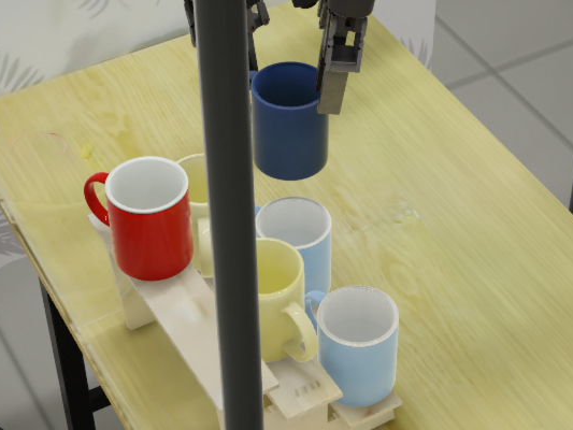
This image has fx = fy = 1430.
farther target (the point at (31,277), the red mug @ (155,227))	The point at (31,277).
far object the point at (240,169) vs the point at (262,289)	The point at (262,289).
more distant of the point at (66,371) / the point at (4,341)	The point at (4,341).
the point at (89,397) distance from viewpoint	2.2m.
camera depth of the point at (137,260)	1.4m.
